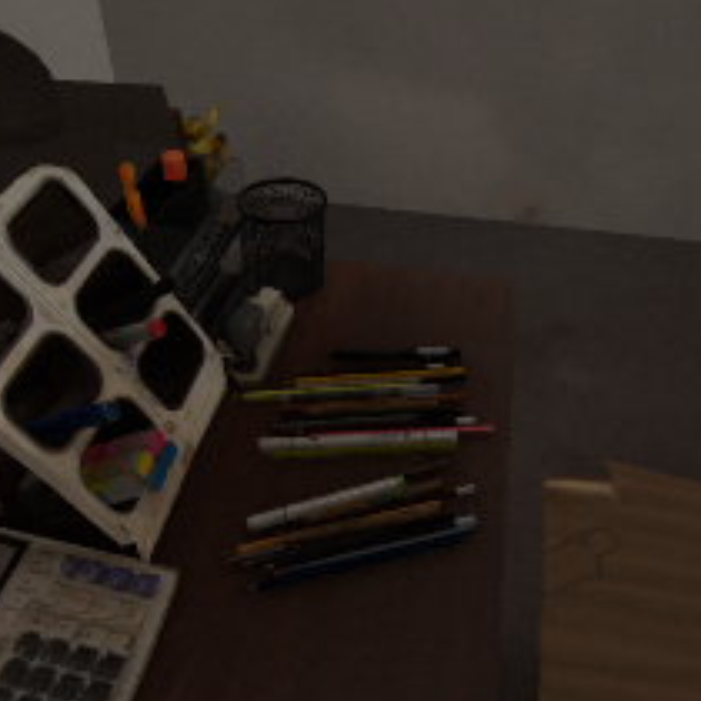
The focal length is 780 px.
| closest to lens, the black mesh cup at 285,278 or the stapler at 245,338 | stapler |
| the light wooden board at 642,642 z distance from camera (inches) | 31.2 |
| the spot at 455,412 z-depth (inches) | 26.4 |
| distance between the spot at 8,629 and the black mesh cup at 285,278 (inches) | 18.0 |
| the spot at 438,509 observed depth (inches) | 23.1 |
